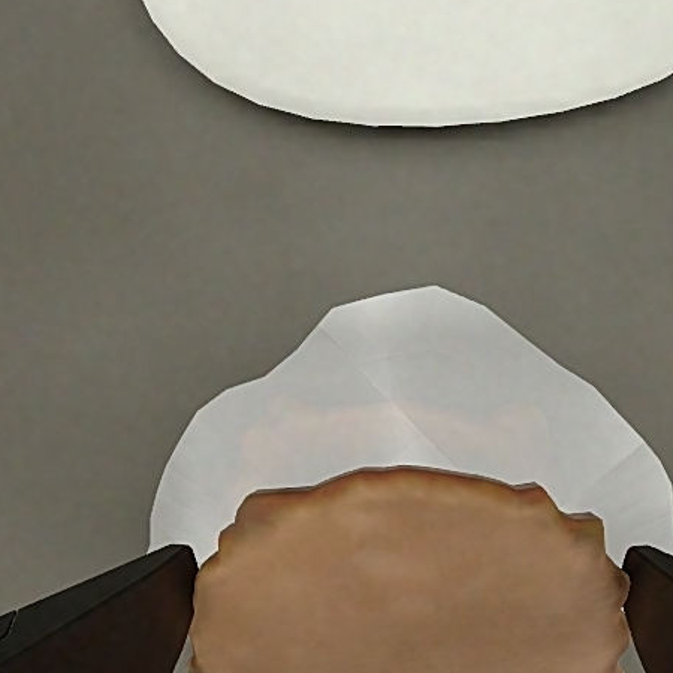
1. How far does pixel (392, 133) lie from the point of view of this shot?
8.9 cm.
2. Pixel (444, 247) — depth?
9.3 cm.
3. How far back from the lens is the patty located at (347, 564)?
7.2 cm.
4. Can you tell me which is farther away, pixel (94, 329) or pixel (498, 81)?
Pixel (94, 329).
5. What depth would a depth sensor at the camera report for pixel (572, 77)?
7.1 cm.
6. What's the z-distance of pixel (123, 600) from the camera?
6.2 cm.
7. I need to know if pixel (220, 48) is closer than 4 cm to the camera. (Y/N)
N.
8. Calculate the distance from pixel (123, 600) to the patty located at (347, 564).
3.5 cm.
